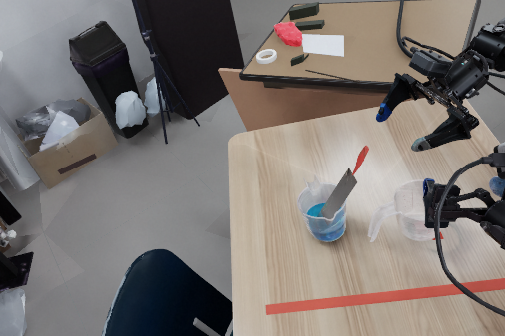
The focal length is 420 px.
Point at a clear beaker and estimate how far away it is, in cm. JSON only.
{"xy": [317, 191], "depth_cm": 85.3}
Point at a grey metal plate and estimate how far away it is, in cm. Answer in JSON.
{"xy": [342, 186], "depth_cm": 80.0}
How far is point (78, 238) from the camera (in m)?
2.09
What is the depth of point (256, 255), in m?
0.86
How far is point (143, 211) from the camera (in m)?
2.11
